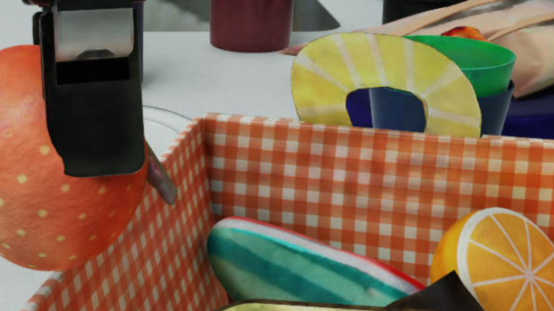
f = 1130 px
**Question:** How far does the dark red tumbler @ [253, 18] lie from the point of view of this shot? Round it. Spell it out.
**Answer:** One hundred two centimetres

**Question:** How far does the strawberry @ [24, 168] lie from the point of view of this shot? Round it. Spell it out.
**Answer:** Twenty-five centimetres

**Question:** How far does point [184, 19] lie from the point of view of this shot? Round it. Spell it out.
**Answer:** One hundred forty-seven centimetres

**Question:** How far does point [184, 23] lie from the point of view of this shot? Round it. Spell it out.
**Answer:** One hundred forty-eight centimetres

**Question:** How far does point [208, 22] lie from the point of view of this shot? Round it. Spell it out.
**Answer:** One hundred forty-eight centimetres

**Question:** How far does point [226, 131] lie from the point of view of this shot? Round it. Spell it out.
**Answer:** Fifty centimetres

**Question:** which one closer to camera, point [65, 274] or point [81, 35]?
**Answer:** Point [81, 35]

**Question:** Q: distance between the strawberry @ [24, 168] and the dark red tumbler @ [253, 18]? Round it. Spell it out.
**Answer:** Seventy-nine centimetres

